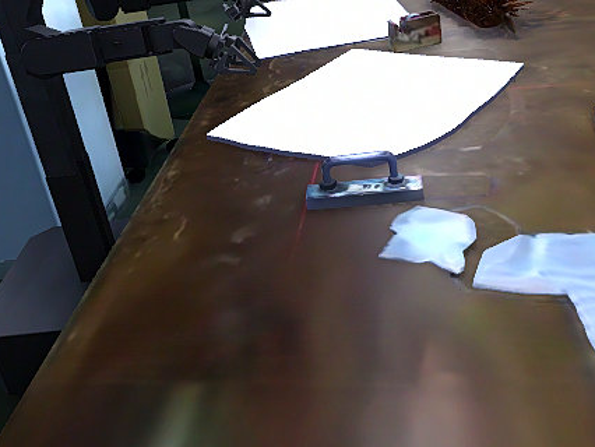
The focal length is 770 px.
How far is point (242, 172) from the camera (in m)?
1.407
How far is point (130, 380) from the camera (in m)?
0.931
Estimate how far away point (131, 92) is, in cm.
316.9
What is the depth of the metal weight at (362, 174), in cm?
124.9
